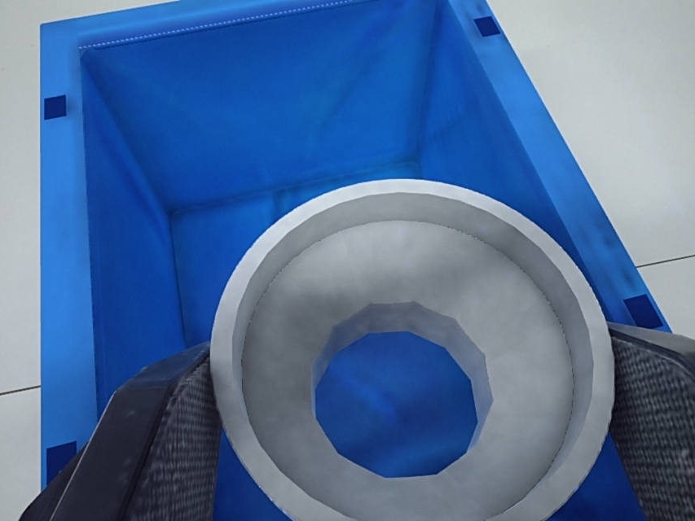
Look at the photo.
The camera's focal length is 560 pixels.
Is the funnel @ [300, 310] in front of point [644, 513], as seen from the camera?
Nope
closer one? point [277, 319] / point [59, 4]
Point [277, 319] is closer.
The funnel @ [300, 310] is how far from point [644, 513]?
Straight line: 66 mm.
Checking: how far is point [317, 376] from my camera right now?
Point [317, 376] sits about 123 mm away.
